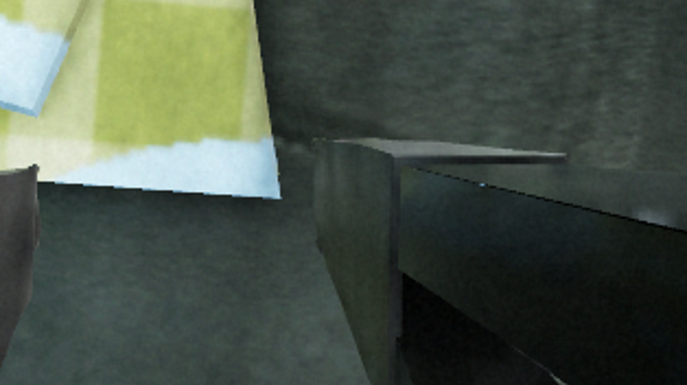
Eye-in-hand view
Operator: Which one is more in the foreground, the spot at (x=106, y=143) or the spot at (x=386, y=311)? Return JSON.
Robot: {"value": "spot at (x=386, y=311)"}
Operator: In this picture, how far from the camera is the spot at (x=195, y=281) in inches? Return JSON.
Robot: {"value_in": 7.7}
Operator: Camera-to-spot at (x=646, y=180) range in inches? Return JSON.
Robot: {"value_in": 2.8}
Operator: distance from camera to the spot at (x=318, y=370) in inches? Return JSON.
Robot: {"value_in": 8.0}
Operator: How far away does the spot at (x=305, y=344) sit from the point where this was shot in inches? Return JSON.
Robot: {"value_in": 7.9}
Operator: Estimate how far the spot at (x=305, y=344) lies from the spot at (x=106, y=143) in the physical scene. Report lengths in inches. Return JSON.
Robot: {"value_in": 2.1}
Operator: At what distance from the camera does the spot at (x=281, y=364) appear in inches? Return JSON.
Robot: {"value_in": 7.9}
